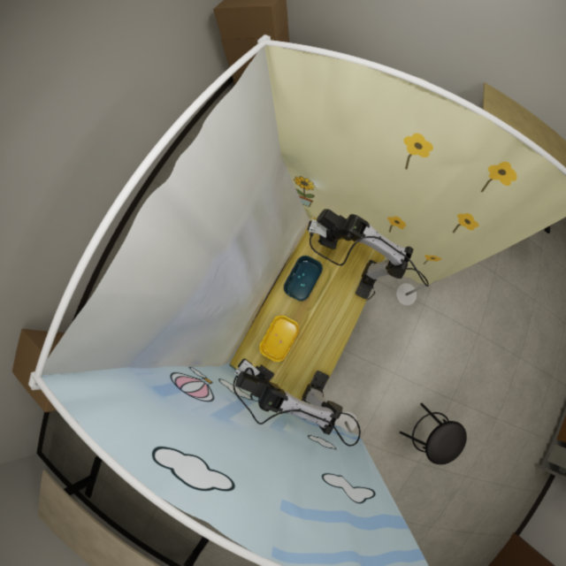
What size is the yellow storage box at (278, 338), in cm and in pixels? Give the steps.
Actual size ≈ 22.3 cm
Opposite edges: (268, 358), (289, 318)
Size in pixels = √((289 − 268)² + (358 − 318)²) = 45 px
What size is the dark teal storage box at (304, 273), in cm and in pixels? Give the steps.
Actual size ≈ 22.5 cm
Opposite edges: (292, 297), (313, 258)
Size in pixels = √((313 − 292)² + (297 − 258)²) = 44 px
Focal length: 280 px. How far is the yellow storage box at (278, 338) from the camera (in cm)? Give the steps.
Distance from the camera = focal length × actual size ÷ size in pixels = 280 × 22.3 ÷ 45 = 138.8 cm
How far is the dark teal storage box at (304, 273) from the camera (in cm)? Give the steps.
Distance from the camera = focal length × actual size ÷ size in pixels = 280 × 22.5 ÷ 44 = 143.2 cm
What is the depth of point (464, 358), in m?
1.928
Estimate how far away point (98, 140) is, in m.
1.645
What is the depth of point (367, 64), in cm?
47.6
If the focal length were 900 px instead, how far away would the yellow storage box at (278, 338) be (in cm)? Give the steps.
Distance from the camera = focal length × actual size ÷ size in pixels = 900 × 22.3 ÷ 45 = 446.0 cm
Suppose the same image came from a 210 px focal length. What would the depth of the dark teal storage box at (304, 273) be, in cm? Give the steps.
Distance from the camera = focal length × actual size ÷ size in pixels = 210 × 22.5 ÷ 44 = 107.4 cm
